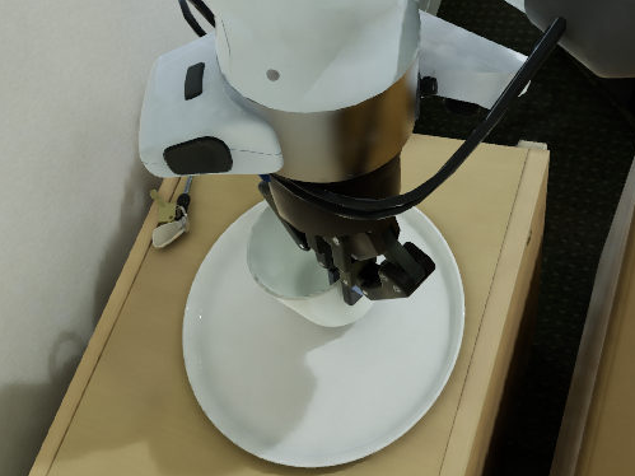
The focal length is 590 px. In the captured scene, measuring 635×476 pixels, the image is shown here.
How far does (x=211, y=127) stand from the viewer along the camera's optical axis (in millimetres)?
251

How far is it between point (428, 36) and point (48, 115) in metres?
0.467

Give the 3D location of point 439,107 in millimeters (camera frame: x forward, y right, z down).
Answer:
(1434, 298, -317)

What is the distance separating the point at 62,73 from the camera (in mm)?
636

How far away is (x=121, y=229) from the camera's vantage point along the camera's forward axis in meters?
0.753

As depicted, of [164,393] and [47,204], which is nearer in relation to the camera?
[164,393]

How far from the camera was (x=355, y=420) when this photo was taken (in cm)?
48.5

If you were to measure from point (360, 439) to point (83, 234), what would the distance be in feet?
1.375

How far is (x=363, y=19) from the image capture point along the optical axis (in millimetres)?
203

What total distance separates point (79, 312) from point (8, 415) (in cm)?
13.6

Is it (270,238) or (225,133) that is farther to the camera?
(270,238)

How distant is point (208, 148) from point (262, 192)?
129 millimetres

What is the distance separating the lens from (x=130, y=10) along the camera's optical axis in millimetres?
702

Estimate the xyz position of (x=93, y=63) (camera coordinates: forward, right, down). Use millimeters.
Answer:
(668, -249, -194)

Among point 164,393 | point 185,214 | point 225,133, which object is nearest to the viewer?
point 225,133

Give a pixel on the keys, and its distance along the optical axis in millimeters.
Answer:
(174, 210), 634 millimeters

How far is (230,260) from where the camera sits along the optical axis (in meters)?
0.587

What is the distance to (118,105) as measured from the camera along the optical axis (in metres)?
0.712
